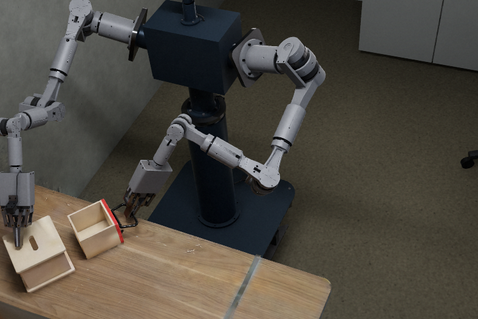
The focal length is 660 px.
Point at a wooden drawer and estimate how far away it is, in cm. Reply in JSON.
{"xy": [100, 236], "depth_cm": 191.6}
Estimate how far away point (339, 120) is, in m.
3.421
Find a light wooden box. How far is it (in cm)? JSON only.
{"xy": [47, 256], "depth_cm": 184.7}
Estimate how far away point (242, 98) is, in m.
3.644
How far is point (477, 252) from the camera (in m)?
2.773
